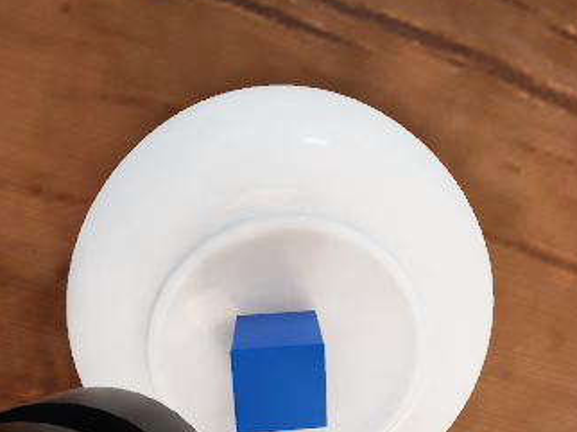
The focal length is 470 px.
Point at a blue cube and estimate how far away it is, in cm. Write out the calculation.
Position in the image: (267, 368)
Opposite edges: (274, 313), (283, 430)
Size in the image = √((283 − 274)² + (430 − 313)²) = 117 px
True size ≈ 2.5 cm
Distance from the camera = focal length × true size ÷ size in the image = 470 × 2.5 ÷ 117 = 10.0 cm
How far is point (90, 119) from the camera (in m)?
0.152
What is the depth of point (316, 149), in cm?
11.2
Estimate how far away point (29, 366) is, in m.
0.168
